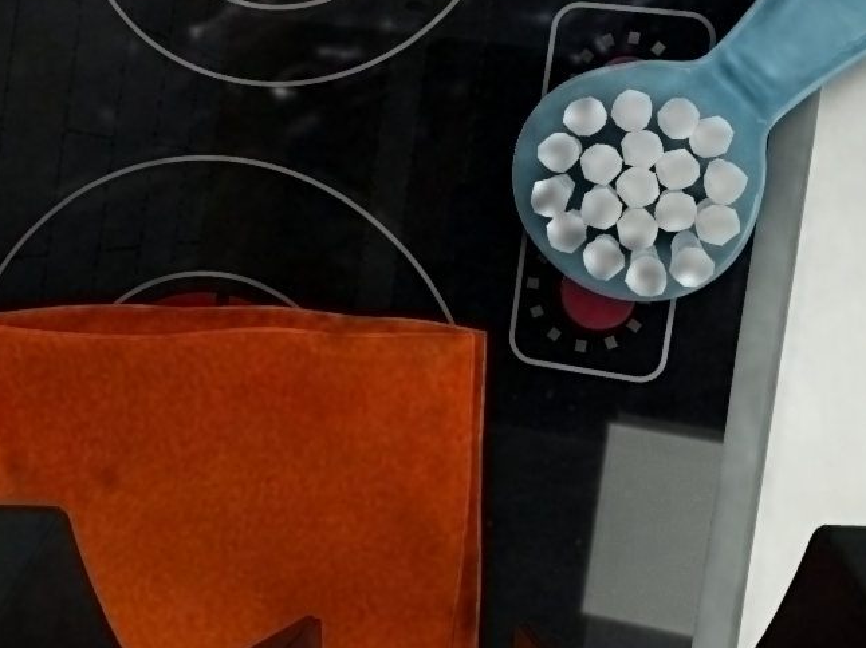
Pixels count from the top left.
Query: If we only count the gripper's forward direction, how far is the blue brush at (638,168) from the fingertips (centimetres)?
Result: approx. 1.9 cm
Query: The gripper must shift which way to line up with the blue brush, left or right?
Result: right
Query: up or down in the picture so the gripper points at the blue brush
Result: up
